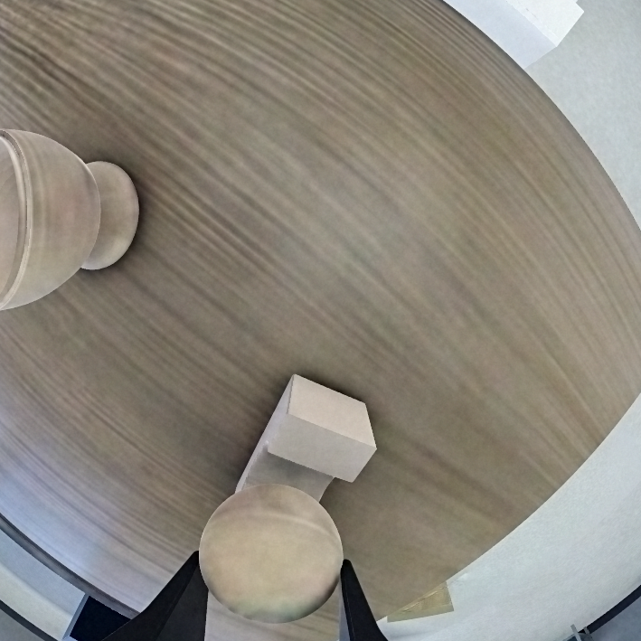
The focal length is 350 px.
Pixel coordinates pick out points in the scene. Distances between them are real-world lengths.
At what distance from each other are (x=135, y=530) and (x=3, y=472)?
0.354 ft

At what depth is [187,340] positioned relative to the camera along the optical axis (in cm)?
12.2

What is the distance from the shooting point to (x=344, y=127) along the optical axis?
0.336ft

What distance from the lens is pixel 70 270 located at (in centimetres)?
7.8

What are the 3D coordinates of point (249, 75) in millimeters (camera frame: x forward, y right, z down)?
(97, -24, -83)

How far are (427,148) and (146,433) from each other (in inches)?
6.17

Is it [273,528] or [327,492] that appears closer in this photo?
[273,528]

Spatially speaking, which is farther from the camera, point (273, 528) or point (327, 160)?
point (327, 160)

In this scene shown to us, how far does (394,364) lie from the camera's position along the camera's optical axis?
0.125m

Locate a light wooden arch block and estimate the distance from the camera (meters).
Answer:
[306, 461], 0.101 meters

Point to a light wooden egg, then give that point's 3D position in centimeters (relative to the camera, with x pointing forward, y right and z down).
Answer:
(260, 568), at (6.6, -1.4, 5.7)

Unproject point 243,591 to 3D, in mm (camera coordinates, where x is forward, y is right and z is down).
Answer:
(64, -18, 64)

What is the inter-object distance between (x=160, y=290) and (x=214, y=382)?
40mm

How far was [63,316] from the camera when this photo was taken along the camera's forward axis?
0.120m

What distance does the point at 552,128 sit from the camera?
99 mm

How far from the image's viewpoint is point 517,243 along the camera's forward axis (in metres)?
0.112

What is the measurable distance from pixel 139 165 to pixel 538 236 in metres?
0.147

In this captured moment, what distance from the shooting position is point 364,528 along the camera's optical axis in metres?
0.149

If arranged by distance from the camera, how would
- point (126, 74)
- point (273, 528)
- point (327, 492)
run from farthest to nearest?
1. point (327, 492)
2. point (126, 74)
3. point (273, 528)
